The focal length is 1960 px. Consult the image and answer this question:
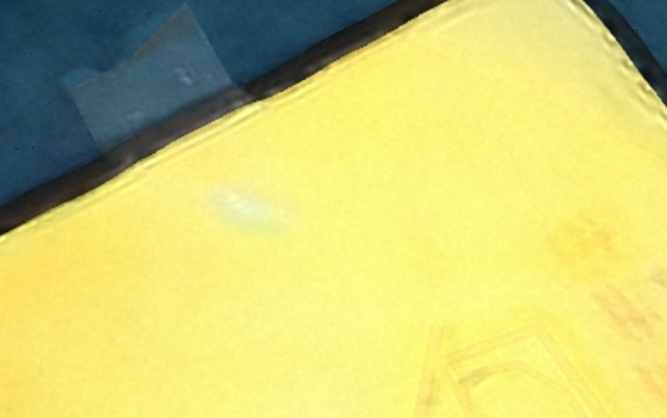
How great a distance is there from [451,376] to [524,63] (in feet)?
0.392

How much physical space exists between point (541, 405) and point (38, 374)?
0.163 meters

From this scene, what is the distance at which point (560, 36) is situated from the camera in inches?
27.23

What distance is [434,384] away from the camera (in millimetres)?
635

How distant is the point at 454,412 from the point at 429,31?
14.0 centimetres

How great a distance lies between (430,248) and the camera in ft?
2.150

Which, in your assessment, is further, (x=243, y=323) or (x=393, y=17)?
(x=393, y=17)

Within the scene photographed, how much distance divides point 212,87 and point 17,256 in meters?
0.091

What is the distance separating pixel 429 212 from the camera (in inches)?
26.01

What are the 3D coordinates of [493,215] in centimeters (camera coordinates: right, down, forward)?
(5.4, 0.2, 66.1)

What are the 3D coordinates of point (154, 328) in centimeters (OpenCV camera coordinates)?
(-5.8, 3.9, 63.8)

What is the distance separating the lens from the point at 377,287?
25.53 inches

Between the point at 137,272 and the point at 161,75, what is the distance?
7.6 centimetres

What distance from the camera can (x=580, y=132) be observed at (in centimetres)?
67.6

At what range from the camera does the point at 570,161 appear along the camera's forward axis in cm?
67.1

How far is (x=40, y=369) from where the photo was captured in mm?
630

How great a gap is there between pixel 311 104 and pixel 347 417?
11.3 cm

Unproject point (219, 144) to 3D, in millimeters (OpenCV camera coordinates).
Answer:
(-39, -22, 667)

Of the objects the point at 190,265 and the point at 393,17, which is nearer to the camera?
the point at 190,265

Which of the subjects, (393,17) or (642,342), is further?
(393,17)

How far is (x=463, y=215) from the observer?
26.01 inches
